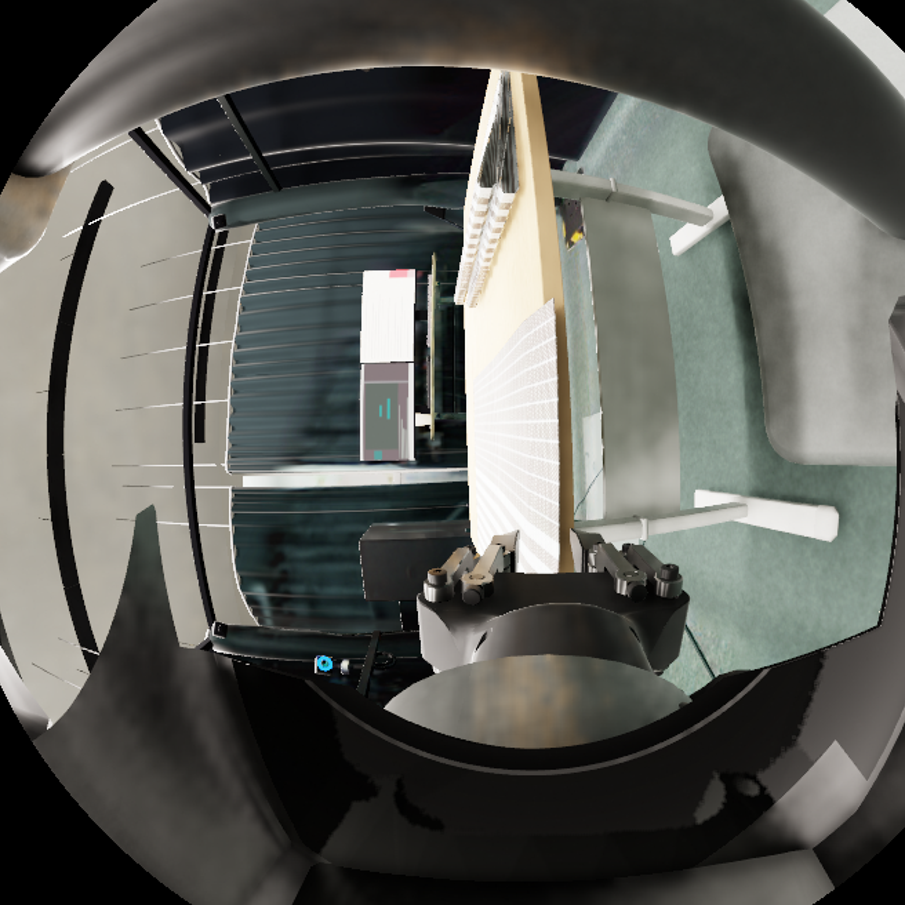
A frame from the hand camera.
| the striped placemat at (527, 482) forward offset from the jaw tips along the tool axis | 54 mm |
| fingertip aim correction toward the striped placemat at (527, 482) | 12 mm to the left, 24 mm up |
| side shift to align with the surface at (880, 464) | 374 mm to the right |
| the surface at (880, 464) along-axis offset from the jaw tips | 67 mm |
| the surface at (849, 391) left-right relation to gripper | right |
| TCP approach distance the surface at (542, 251) | 35 mm |
| fingertip advance needed to reach the surface at (849, 391) | 104 mm |
